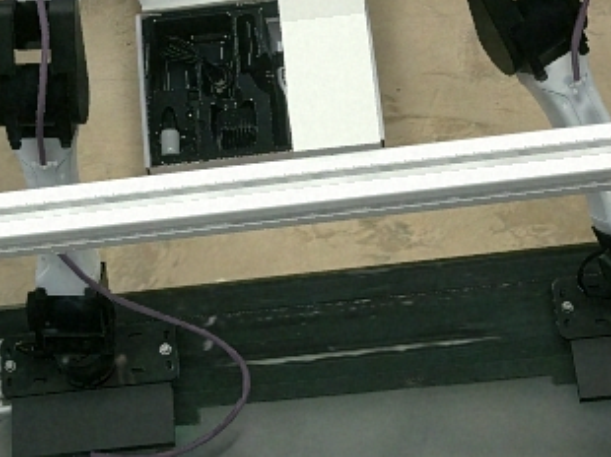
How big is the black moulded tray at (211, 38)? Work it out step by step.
Actual size ≈ 15.1 cm
Opposite edges: (146, 90), (273, 77)
Apparent size = √((273 - 146)² + (90 - 77)²) = 128 px
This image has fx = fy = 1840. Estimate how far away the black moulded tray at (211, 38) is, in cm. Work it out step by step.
Depth = focal length · actual size / apparent size = 1840 · 15.1 / 128 = 217.1 cm
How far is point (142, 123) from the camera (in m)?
2.120
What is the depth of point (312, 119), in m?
1.062
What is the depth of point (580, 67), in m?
1.817
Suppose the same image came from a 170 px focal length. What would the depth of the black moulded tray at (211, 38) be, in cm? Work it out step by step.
Depth = focal length · actual size / apparent size = 170 · 15.1 / 128 = 20.1 cm
